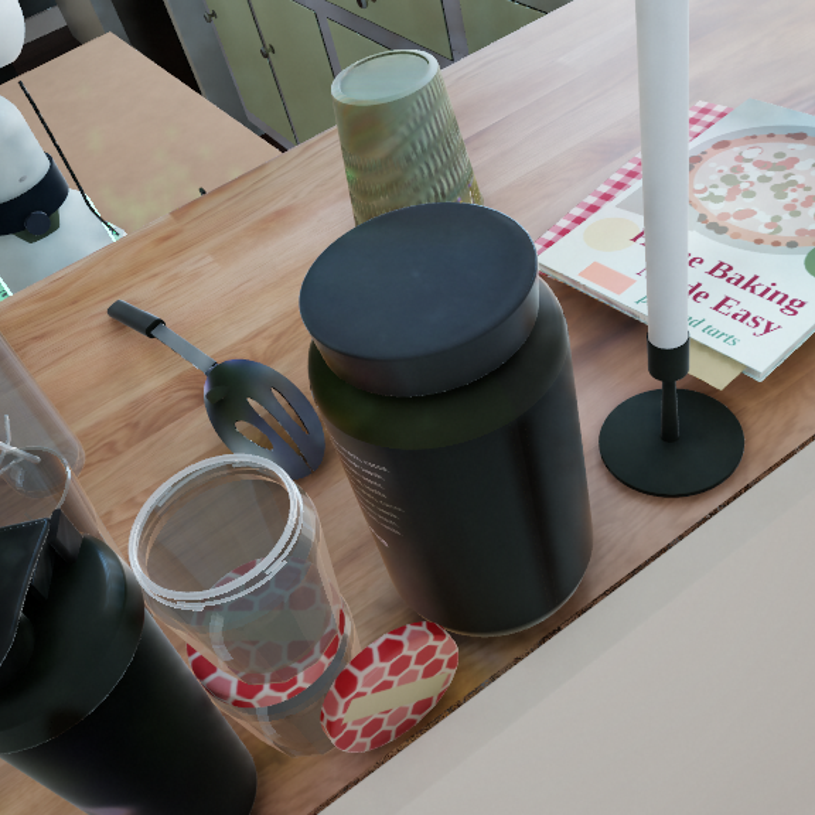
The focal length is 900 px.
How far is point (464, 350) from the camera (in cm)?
37.8
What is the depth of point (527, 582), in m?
0.491
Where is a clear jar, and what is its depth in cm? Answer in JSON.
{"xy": [269, 592], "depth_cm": 38.1}
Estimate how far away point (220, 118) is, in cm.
139.0
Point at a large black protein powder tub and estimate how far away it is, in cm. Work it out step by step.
Position in the image: (508, 487)
Edges: (357, 500), (581, 440)
Apparent span = sqrt((581 - 357)^2 + (500 - 440)^2) = 232 px
Actual span ≈ 12.0 cm
Distance = focal length * actual span / apparent span = 900 * 12.0 / 232 = 46.6 cm
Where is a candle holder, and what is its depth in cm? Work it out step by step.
Position in the image: (644, 428)
Edges: (599, 455), (707, 395)
Apparent span = sqrt((707 - 599)^2 + (455 - 395)^2) = 124 px
Actual span ≈ 8.9 cm
Distance = focal length * actual span / apparent span = 900 * 8.9 / 124 = 64.6 cm
